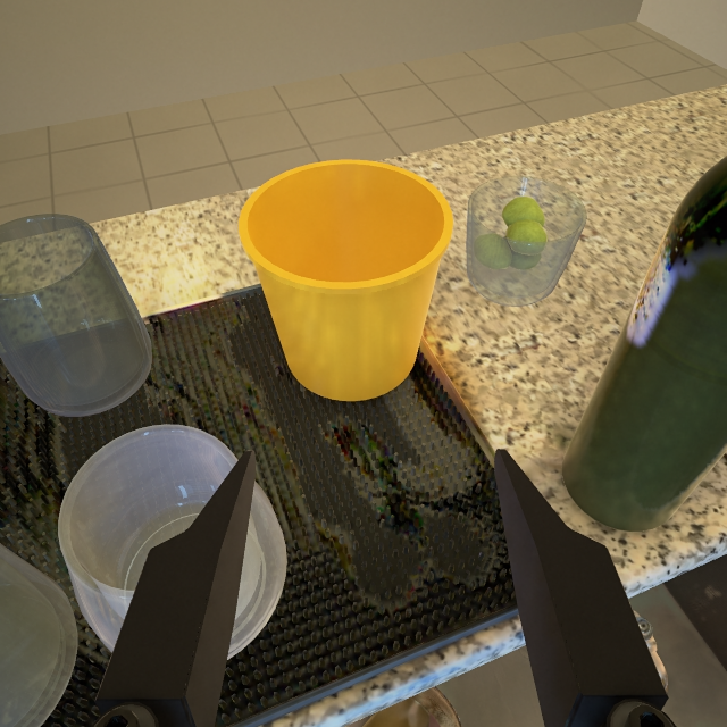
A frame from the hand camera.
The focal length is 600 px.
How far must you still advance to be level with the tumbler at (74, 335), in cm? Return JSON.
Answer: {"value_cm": 18.3}
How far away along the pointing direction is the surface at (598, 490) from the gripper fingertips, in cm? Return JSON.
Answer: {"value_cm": 12.8}
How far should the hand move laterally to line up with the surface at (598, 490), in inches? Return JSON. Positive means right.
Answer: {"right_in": 5.0}
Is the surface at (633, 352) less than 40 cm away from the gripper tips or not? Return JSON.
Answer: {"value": true}
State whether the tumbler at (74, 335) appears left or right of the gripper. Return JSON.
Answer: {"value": "left"}
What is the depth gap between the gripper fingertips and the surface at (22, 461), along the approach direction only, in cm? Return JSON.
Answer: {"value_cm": 16.8}
